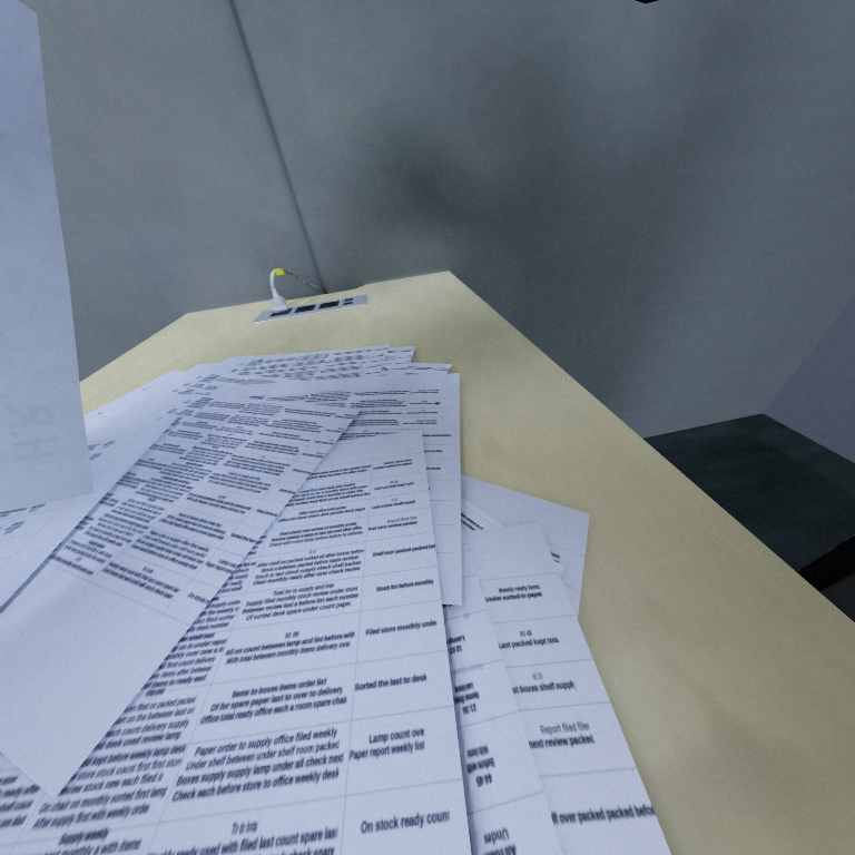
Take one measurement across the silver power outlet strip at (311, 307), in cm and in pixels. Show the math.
True size ~ 21.2 cm
Edges: (257, 317), (367, 298)
Apparent size = sqrt((367 - 257)**2 + (317 - 298)**2) = 112 px
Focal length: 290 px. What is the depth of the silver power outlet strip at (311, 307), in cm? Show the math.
Depth = focal length * true size / apparent size = 290 * 21.2 / 112 = 54.9 cm
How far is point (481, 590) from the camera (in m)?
0.135
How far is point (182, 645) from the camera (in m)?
0.123
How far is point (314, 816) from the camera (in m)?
0.085
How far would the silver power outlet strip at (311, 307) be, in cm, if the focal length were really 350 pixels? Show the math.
Depth = focal length * true size / apparent size = 350 * 21.2 / 112 = 66.2 cm
